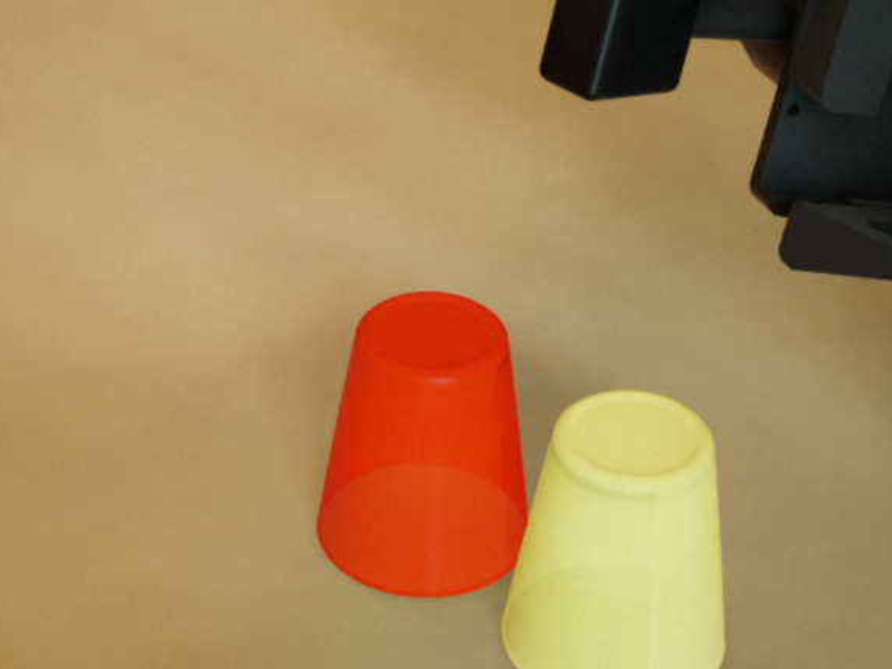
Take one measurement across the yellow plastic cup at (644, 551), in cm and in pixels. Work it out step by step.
Actual span ~ 6.7 cm
Edges: (519, 551), (720, 551)
Span in pixels = 720 - 519 = 201 px
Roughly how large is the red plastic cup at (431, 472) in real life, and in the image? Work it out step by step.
Actual span ~ 10.6 cm
Edges: (407, 596), (466, 298)
Span in pixels = sqrt((466 - 407)**2 + (596 - 298)**2) = 304 px
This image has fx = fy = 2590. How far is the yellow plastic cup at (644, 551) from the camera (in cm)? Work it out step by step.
Distance = focal length * actual span / span in pixels = 2590 * 6.7 / 201 = 86.3 cm
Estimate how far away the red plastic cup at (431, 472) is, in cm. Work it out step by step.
Distance = focal length * actual span / span in pixels = 2590 * 10.6 / 304 = 90.3 cm
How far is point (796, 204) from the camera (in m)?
0.749
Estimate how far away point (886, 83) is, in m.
0.744
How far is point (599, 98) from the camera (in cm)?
72.9
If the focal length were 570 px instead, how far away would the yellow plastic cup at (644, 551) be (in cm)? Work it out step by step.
Distance = focal length * actual span / span in pixels = 570 * 6.7 / 201 = 19.0 cm
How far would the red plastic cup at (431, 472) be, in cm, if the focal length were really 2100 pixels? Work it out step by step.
Distance = focal length * actual span / span in pixels = 2100 * 10.6 / 304 = 73.2 cm
